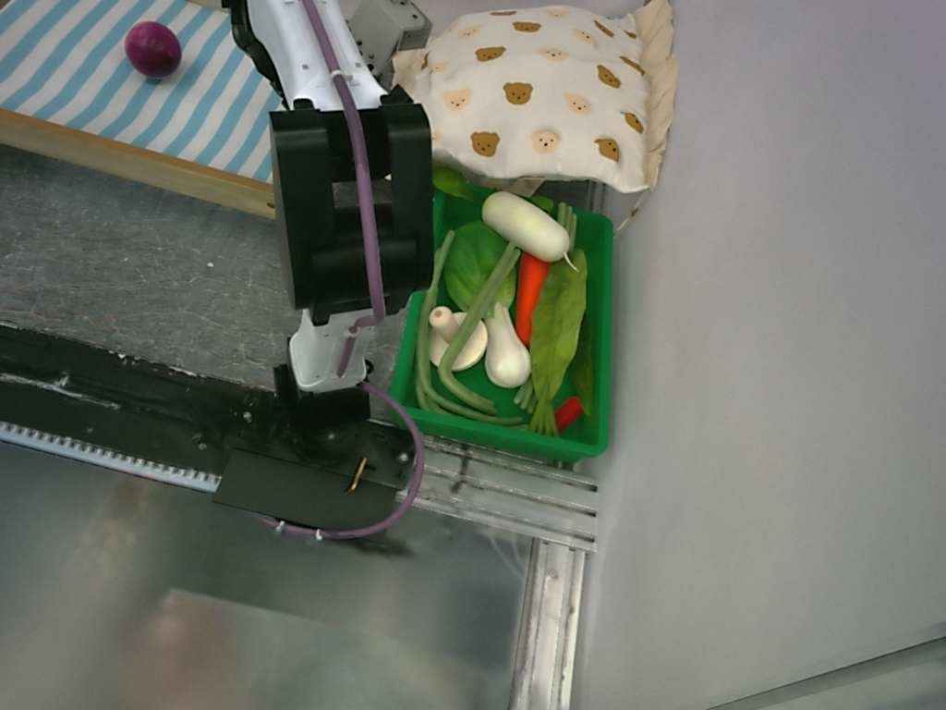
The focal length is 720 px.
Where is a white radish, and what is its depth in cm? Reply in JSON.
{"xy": [507, 207], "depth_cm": 92.7}
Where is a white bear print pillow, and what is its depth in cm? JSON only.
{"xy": [539, 111], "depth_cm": 92.7}
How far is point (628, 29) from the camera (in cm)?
109.4
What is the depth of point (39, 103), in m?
0.874
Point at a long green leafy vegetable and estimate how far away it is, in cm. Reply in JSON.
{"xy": [551, 316], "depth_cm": 88.8}
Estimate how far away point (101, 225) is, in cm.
90.3
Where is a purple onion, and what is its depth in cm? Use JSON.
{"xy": [156, 62], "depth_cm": 89.7}
